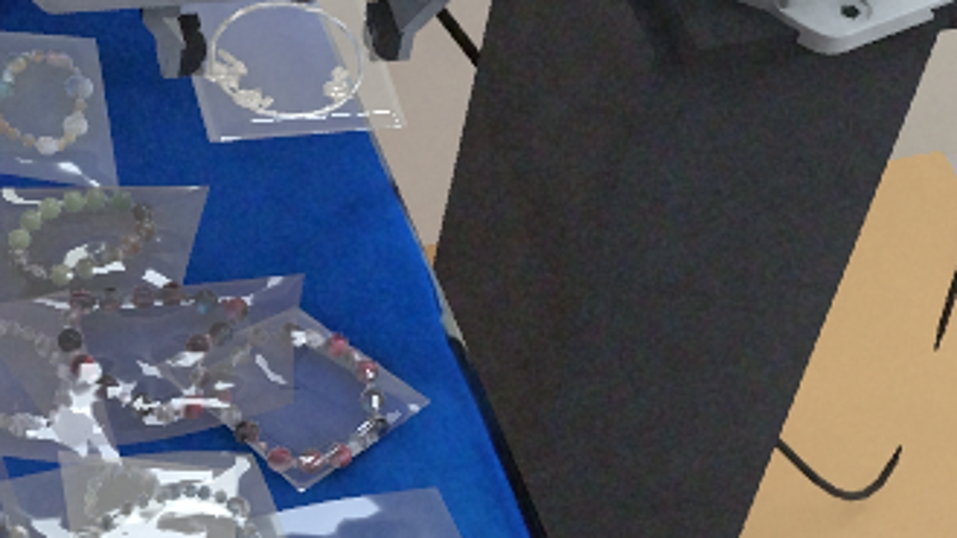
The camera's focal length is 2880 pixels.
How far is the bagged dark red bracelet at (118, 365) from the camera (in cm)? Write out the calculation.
Real size ≈ 9.9 cm
Edge pixels: (14, 376), (293, 349)
Apparent size = √((293 − 14)² + (376 − 349)²) = 280 px
Distance = focal length × real size / apparent size = 2880 × 9.9 / 280 = 101.8 cm
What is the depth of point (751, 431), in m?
1.451
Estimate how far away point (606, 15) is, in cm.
121.0
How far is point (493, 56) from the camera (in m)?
1.342
